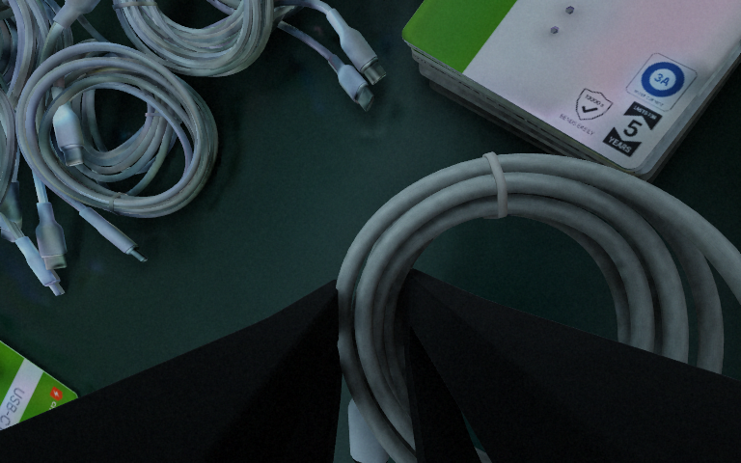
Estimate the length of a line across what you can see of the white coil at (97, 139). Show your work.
Physical size ≈ 7.9 cm
Edge pixels: (53, 190), (163, 65)
Size in pixels = sqrt((163 - 53)^2 + (190 - 65)^2) = 167 px
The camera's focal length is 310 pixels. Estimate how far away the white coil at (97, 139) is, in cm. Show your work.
Depth = focal length * physical size / size in pixels = 310 * 7.9 / 167 = 14.7 cm
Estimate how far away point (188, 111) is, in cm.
15.4
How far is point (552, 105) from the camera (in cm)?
11.2
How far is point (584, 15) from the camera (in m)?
0.11
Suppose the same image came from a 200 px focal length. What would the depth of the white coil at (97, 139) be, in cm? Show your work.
Depth = focal length * physical size / size in pixels = 200 * 7.9 / 167 = 9.5 cm
